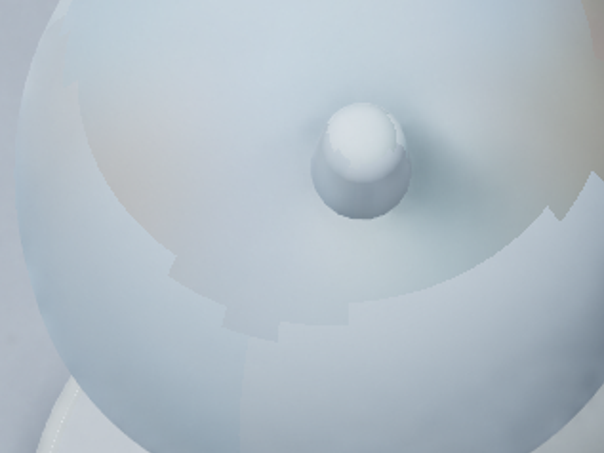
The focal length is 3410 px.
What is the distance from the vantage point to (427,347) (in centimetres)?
43.9

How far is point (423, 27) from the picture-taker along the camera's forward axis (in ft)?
1.441

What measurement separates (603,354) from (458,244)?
0.039 meters

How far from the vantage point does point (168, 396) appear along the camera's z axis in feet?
1.481

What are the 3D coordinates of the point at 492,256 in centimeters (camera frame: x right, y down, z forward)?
(2.4, 0.4, 43.7)

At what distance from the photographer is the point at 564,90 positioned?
17.48 inches

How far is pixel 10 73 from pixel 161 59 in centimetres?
22.1

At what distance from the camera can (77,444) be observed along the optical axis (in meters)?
0.596

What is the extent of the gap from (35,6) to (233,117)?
23.5cm

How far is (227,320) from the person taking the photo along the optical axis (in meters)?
0.438

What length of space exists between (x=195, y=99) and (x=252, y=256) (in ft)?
0.071

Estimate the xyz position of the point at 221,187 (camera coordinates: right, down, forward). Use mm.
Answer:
(-10, -5, 435)

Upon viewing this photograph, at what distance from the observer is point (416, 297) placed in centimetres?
43.5

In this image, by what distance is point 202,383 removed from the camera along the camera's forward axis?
44.6 cm

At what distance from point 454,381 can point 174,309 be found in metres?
0.038

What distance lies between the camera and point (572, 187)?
0.443 meters

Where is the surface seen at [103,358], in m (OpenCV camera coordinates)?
(-0.026, 0.018, 0.456)

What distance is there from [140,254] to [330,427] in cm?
3.4
